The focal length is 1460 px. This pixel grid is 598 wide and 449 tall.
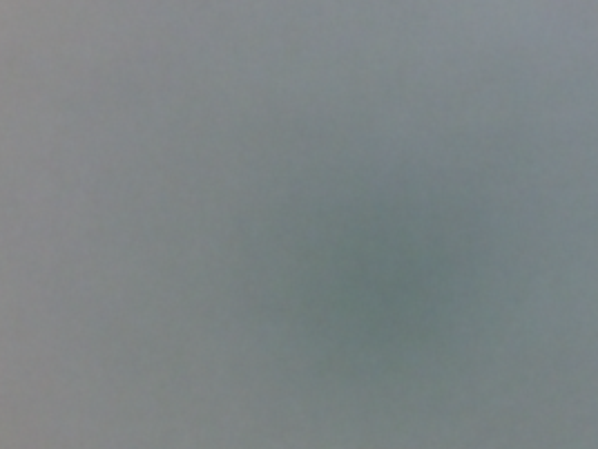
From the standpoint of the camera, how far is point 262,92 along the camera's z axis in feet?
0.866

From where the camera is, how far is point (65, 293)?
10.12 inches

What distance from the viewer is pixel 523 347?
0.991 feet

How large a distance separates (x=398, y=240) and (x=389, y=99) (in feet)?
0.091

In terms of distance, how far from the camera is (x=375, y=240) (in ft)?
0.922

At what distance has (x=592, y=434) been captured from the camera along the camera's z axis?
316 millimetres

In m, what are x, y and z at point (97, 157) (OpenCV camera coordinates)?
(-0.035, -0.011, 0.254)

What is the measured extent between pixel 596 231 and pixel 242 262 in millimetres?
80

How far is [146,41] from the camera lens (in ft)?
0.829

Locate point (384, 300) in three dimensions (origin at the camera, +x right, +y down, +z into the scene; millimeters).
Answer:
(17, 15, 285)

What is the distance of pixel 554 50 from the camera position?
11.36 inches

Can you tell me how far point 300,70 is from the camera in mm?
266

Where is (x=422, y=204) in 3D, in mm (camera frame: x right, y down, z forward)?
(24, -4, 284)

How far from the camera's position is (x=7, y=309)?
0.253 m
